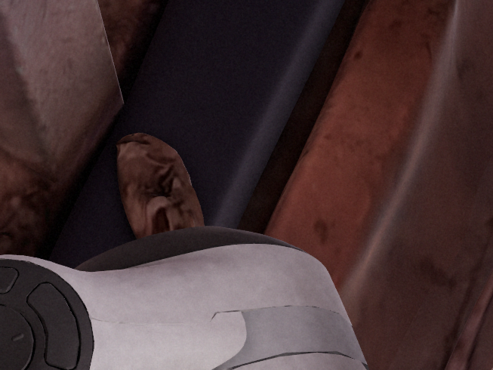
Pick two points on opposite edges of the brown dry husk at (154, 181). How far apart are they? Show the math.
Physical size ≈ 4.3 cm
Edge pixels: (119, 189), (189, 175)
Apparent size = √((189 − 119)² + (189 − 175)²) = 71 px
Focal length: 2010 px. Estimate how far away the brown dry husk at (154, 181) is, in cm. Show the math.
Distance from the camera = focal length × physical size ÷ apparent size = 2010 × 4.3 ÷ 71 = 121.7 cm
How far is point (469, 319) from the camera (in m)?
1.30
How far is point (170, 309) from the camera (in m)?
0.68
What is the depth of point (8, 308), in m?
0.65
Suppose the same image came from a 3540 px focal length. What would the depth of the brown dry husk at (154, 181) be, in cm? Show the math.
Distance from the camera = focal length × physical size ÷ apparent size = 3540 × 4.3 ÷ 71 = 214.4 cm
